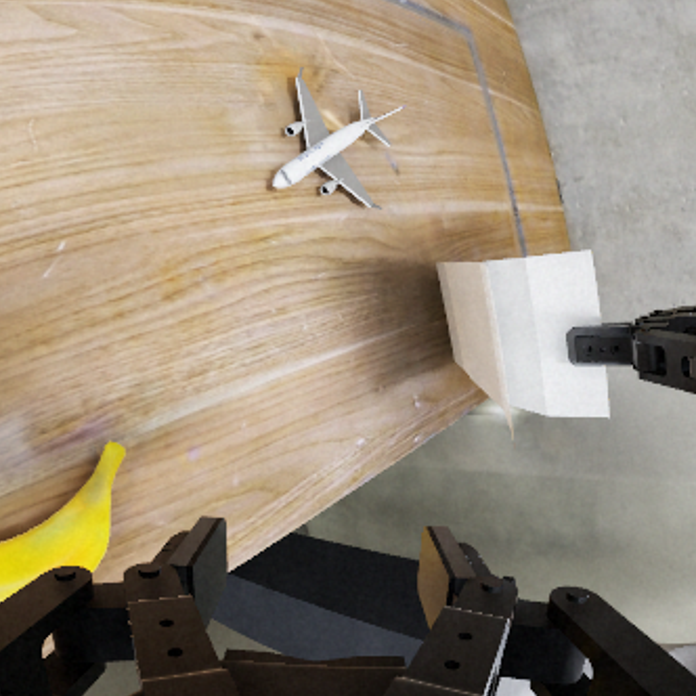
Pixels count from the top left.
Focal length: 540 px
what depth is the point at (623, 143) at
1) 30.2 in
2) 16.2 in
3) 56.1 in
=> 1) 30.2 in
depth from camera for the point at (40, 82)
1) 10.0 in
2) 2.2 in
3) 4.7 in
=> 1) 10.0 in
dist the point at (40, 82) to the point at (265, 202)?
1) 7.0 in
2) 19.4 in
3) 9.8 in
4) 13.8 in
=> 1) 7.0 in
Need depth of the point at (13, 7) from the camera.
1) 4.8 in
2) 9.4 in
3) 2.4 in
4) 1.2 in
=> 2) 9.4 in
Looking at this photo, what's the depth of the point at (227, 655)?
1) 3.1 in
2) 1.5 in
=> 1) 3.1 in
